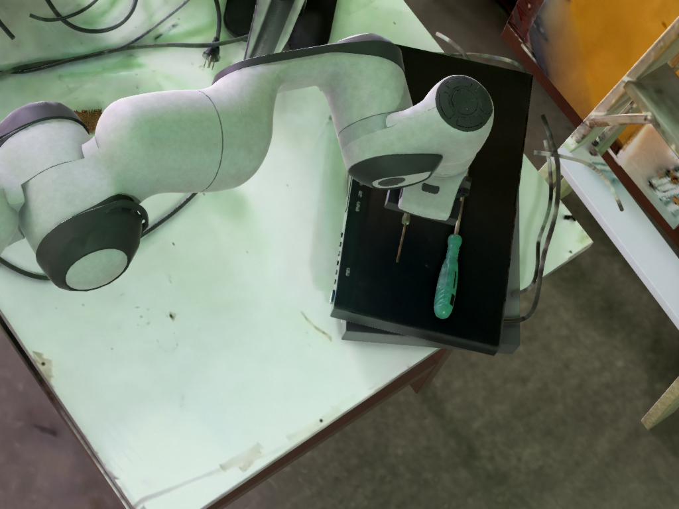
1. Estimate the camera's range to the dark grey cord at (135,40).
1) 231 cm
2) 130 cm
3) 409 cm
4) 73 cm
1
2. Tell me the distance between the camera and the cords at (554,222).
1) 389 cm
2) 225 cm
2
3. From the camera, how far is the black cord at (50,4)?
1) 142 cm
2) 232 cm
2
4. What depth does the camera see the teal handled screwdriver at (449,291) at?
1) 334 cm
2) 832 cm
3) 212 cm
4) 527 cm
3
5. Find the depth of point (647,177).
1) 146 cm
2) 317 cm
2
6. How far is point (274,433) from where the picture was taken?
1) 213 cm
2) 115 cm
1
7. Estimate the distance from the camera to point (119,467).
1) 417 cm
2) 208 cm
2
